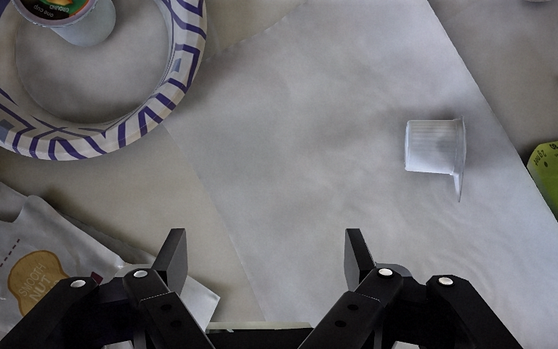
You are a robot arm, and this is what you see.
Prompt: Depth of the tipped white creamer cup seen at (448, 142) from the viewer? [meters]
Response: About 0.260 meters.

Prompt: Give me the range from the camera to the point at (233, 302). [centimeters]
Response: About 28.7 centimeters.

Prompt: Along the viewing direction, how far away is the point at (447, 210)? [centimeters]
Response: About 28.9 centimeters.

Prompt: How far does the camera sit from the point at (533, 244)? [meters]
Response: About 0.277 meters.

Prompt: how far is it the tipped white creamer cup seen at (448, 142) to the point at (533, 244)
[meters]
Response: About 0.081 meters.

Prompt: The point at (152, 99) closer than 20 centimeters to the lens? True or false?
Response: False.

